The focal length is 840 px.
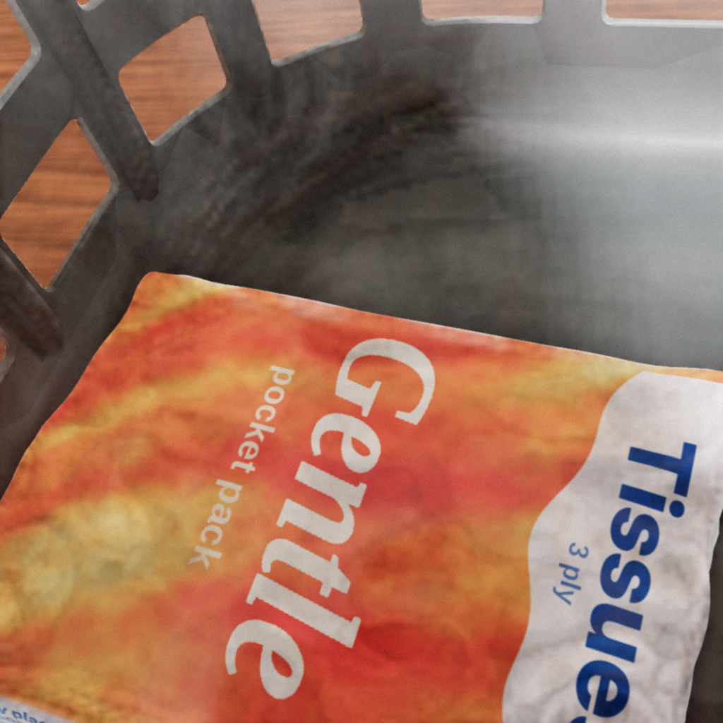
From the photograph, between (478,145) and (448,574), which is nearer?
(448,574)

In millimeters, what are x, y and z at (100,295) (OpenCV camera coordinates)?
(-39, -10, 126)

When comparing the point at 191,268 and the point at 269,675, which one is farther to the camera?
the point at 191,268

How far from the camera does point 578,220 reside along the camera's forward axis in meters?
0.136

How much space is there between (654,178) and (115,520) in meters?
0.102

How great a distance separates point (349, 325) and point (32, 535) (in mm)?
41

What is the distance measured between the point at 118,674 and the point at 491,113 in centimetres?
11.0

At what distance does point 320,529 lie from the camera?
83 mm

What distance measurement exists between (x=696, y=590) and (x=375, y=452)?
0.108ft

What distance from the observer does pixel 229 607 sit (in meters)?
0.079

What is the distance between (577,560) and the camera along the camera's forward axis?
0.078m

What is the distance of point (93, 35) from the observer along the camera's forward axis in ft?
0.377

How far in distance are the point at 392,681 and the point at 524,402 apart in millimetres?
31

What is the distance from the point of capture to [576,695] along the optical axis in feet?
0.234

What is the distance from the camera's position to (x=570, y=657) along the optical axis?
0.073 metres

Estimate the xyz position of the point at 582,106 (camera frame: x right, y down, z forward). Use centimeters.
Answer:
(3.7, -4.3, 14.1)

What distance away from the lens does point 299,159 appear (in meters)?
0.147

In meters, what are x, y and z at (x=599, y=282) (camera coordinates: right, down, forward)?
(0.037, -0.012, 0.128)

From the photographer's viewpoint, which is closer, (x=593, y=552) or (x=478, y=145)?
(x=593, y=552)

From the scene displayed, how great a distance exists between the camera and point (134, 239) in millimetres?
132
